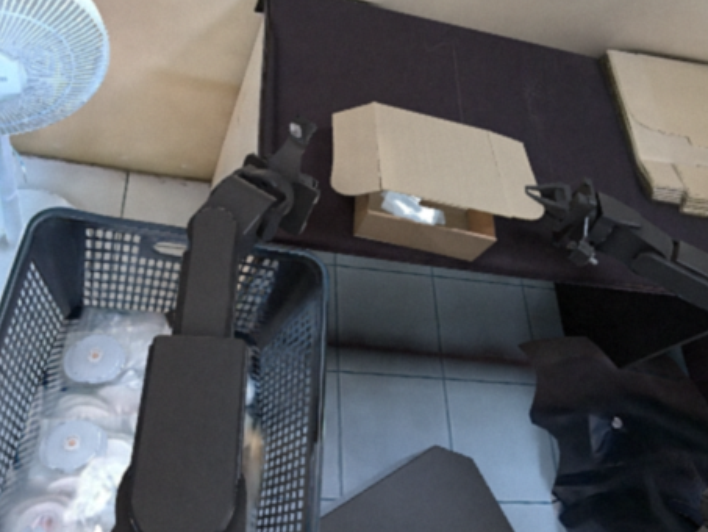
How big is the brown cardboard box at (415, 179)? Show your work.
Physical size ≈ 32.9 cm
Endpoints: (333, 162), (543, 207)
Size in the image = √((543 - 333)² + (207 - 162)²) = 215 px
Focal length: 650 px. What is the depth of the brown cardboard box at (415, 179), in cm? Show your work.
Depth = focal length · physical size / size in the image = 650 · 32.9 / 215 = 99.5 cm
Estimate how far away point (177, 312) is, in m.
0.609
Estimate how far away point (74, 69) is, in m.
0.964
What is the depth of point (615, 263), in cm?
113.7
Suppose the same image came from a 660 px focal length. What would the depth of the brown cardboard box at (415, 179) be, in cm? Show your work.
Depth = focal length · physical size / size in the image = 660 · 32.9 / 215 = 101.0 cm
